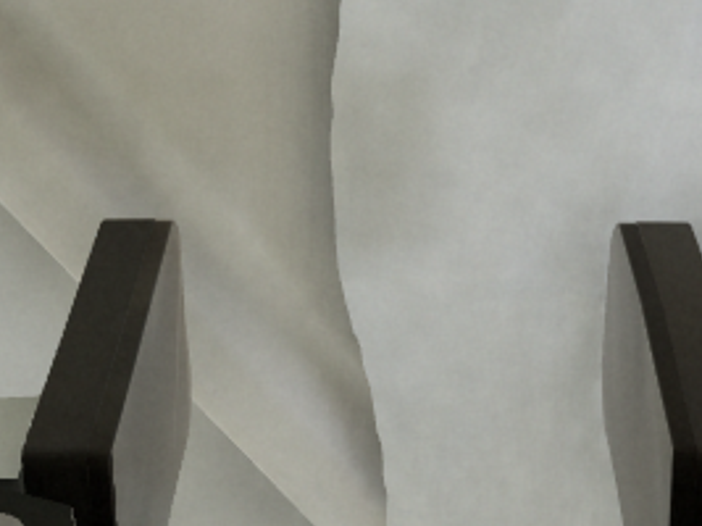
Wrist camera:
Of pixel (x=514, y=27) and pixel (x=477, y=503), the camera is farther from pixel (x=477, y=503).
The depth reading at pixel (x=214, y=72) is 0.170 meters.
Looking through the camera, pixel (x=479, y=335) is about 0.174 meters away.
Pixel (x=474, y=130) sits 0.161 meters from the camera.
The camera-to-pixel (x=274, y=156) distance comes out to 0.175 meters.
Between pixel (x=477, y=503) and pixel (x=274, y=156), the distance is 0.052 meters.
